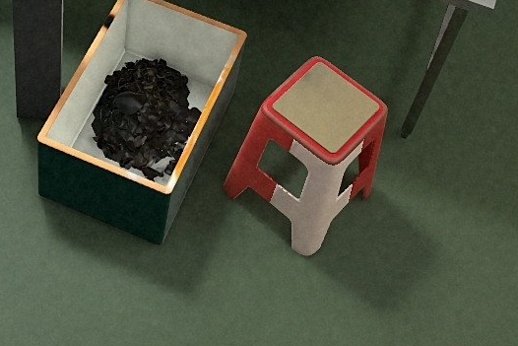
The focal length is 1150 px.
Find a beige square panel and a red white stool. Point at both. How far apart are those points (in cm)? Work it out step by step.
Beige square panel: pixel (322, 107), depth ~ 327.0 cm
Red white stool: pixel (310, 212), depth ~ 335.3 cm
Gap in the image plane ~ 31.0 cm
Depth gap = 335.3 - 327.0 = 8.3 cm
Total distance = sqrt(gap in the image plane**2 + depth gap**2) = sqrt(31.0**2 + 8.3**2) = 32.1 cm
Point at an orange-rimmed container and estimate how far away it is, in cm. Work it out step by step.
Location: (149, 110)
Edges: (88, 215), (185, 8)
Size in pixels = sqrt((185 - 88)**2 + (215 - 8)**2) = 229 px
True size ~ 71.3 cm
Depth = focal length * true size / size in pixels = 1150 * 71.3 / 229 = 358.1 cm
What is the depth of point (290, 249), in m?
3.510
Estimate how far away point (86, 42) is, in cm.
393.1
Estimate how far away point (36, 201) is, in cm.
355.0
